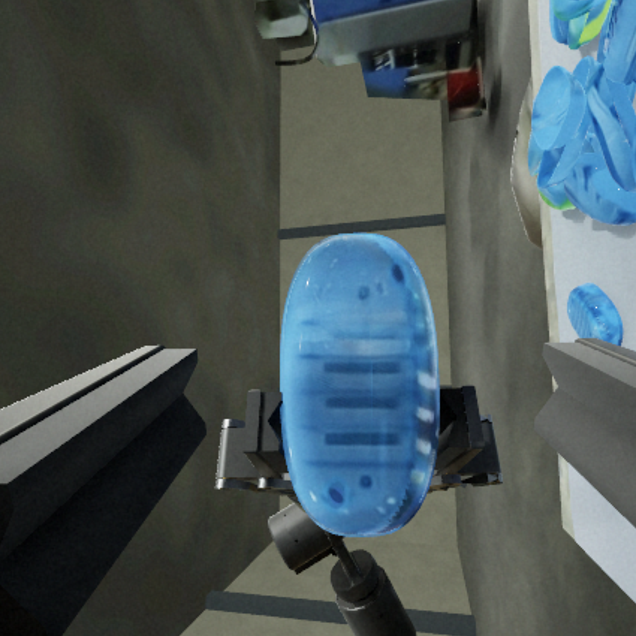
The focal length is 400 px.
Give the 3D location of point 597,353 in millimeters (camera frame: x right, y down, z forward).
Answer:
(57, 8, 77)

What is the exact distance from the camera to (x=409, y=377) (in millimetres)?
130

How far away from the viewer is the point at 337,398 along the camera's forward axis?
5.16 inches

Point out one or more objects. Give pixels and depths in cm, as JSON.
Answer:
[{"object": "blue soap dish", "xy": [368, 418], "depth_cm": 12.9}]

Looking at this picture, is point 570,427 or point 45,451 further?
point 570,427

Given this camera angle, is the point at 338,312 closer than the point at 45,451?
No

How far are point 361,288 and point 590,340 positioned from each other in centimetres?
7.1

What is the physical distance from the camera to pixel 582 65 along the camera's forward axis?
38.8cm

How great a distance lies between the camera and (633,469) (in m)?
0.061

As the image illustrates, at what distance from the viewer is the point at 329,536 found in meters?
0.398

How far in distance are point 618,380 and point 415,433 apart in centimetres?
7.4

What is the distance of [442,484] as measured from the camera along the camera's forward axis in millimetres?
179

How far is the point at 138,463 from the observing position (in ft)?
0.231

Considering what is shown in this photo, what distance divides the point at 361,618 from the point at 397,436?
0.405 meters

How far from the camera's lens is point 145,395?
0.069 m

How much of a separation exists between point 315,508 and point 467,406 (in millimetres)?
64

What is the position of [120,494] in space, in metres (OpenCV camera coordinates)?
(-0.031, 0.028, 0.063)

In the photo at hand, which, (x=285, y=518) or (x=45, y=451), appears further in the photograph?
(x=285, y=518)
